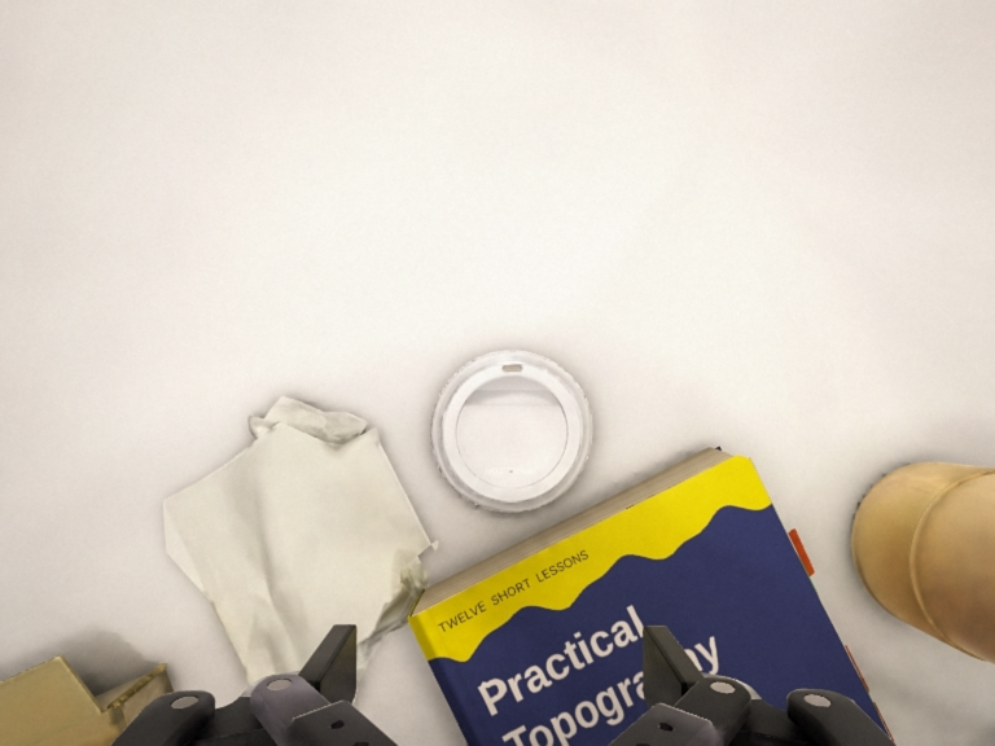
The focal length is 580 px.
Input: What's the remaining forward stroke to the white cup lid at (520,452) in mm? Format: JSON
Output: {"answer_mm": 122}
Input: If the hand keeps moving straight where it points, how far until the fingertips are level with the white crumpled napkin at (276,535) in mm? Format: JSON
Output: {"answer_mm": 126}
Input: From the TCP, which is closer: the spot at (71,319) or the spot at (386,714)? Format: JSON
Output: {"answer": "spot at (386,714)"}
